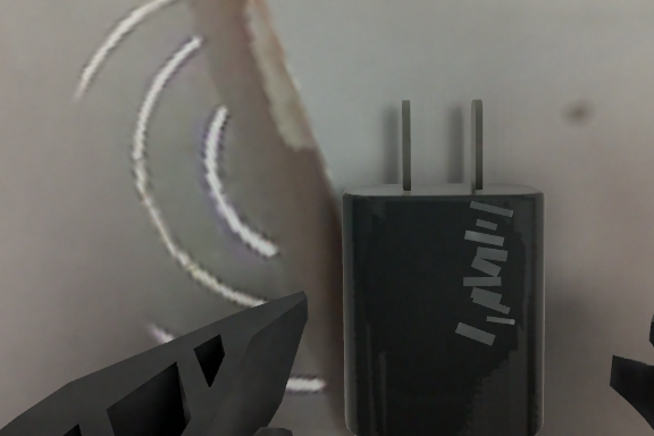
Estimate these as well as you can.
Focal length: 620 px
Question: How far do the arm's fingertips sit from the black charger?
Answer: roughly 0.8cm

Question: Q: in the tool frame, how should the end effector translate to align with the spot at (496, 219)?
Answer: right by 0.6cm, then up by 1.7cm

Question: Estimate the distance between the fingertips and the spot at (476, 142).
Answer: roughly 3.5cm

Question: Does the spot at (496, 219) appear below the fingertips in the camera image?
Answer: no

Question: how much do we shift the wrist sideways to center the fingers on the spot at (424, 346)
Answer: left by 0.6cm

